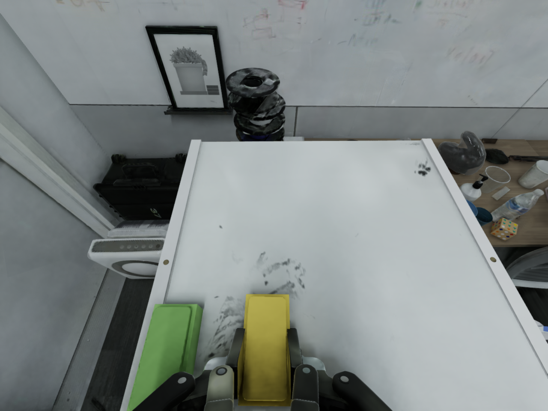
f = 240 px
Prompt: what is the distance from camera to the black framed portrait at column 183, row 70 minus the distance to the spot at pixel column 394, row 348
Use a full sentence.
Response: The black framed portrait at column 183, row 70 is more remote from the camera than the spot at pixel column 394, row 348 by 82.2 centimeters.

Prompt: Which is at less depth: the cup at column 538, row 178 or the filament spool at column 242, row 97? Use a full sentence.
Response: Depth-wise, of the cup at column 538, row 178 and the filament spool at column 242, row 97, the nearer is the filament spool.

Prompt: Tell me: the spot at pixel column 65, row 143 or the spot at pixel column 261, row 80, which is nearer the camera? Use a full sentence.
Response: Of the spot at pixel column 65, row 143 and the spot at pixel column 261, row 80, the one in front from the camera's view is the spot at pixel column 261, row 80.

Prompt: Which is nearer to the camera, would you say: the spot at pixel column 385, row 234 or the water bottle at column 508, row 213? Use a full sentence.
Response: Between the water bottle at column 508, row 213 and the spot at pixel column 385, row 234, the nearer to the camera turns out to be the spot at pixel column 385, row 234.

Prompt: Of the spot at pixel column 97, row 145 and the spot at pixel column 333, row 77, which is a longer way from the camera? Use a full sentence.
Response: Comparing the spot at pixel column 333, row 77 and the spot at pixel column 97, row 145, the more distant object is the spot at pixel column 97, row 145.

Prompt: Distance from the spot at pixel column 72, row 66 to the cup at column 538, row 178? Use a full sentence.
Response: The distance separating the cup at column 538, row 178 and the spot at pixel column 72, row 66 is roughly 207.1 centimeters.

